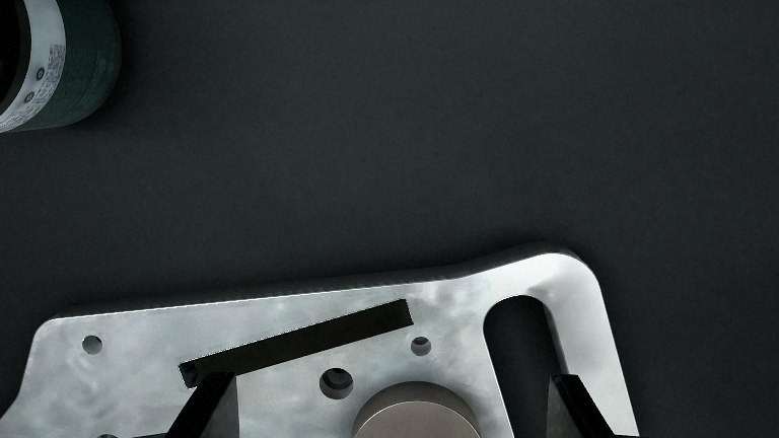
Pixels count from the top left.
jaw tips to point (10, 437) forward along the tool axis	9.5 centimetres
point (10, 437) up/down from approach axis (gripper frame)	down by 6.5 centimetres
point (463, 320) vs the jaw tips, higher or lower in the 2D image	higher
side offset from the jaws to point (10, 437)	left by 15.8 centimetres
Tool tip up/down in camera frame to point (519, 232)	up
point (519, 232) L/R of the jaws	right
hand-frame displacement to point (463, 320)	right by 2.9 centimetres / down by 1.4 centimetres / forward by 9.3 centimetres
